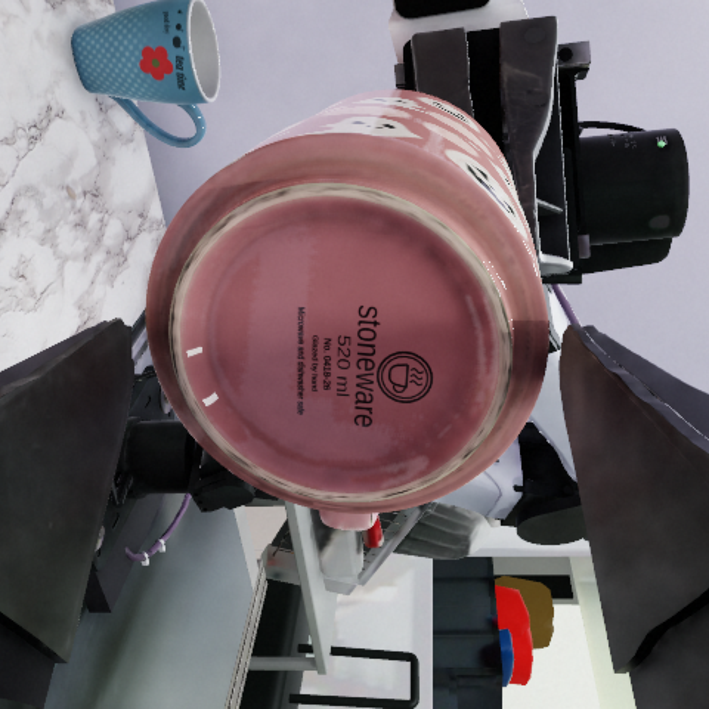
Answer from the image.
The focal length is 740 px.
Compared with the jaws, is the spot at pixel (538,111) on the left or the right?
Right
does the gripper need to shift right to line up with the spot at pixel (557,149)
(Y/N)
Y
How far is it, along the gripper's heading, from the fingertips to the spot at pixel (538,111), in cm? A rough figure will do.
Around 13 cm
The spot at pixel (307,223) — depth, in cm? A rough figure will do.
Around 14 cm
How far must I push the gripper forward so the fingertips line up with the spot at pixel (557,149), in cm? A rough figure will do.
Around 14 cm
